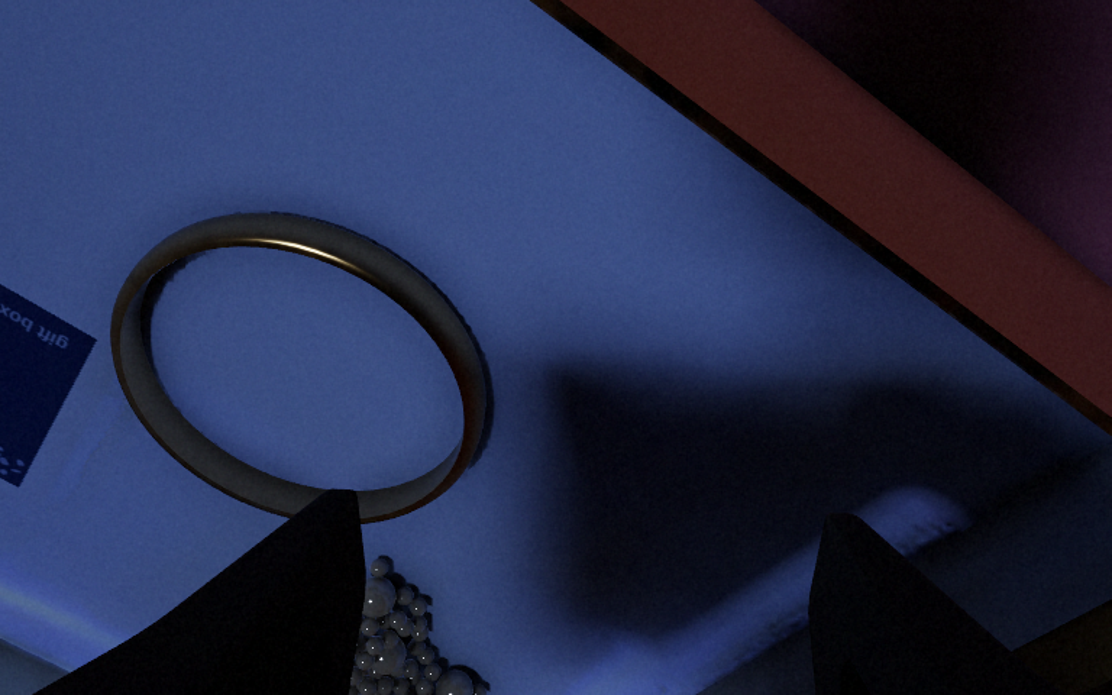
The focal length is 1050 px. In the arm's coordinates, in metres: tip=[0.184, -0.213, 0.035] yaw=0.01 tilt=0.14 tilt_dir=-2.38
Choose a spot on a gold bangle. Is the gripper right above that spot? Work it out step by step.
Gold bangle: at (174, 246)
Where the gripper would land: (639, 242)
Error right in the picture: about -0.072 m
Error up in the picture: about -0.004 m
Picture right, in the arm's axes = (cos(yaw), sin(yaw)) = (cos(0.01), sin(0.01)) = (1.000, 0.010)
Picture up, in the arm's axes = (-sin(yaw), cos(yaw)) = (-0.010, 1.000)
Move = error right * picture right + error up * picture up = -0.072 * (1.000, 0.010) + (-0.004) * (-0.010, 1.000) = (-0.072, -0.005) m
New position = tip + move = (0.184, -0.213) + (-0.072, -0.005) = (0.112, -0.218) m
Distance to move = sqrt((-0.072)^2 + (-0.005)^2) = 0.072 m
Lined up (within 0.02 m)? 0.072 >= 0.02, so no
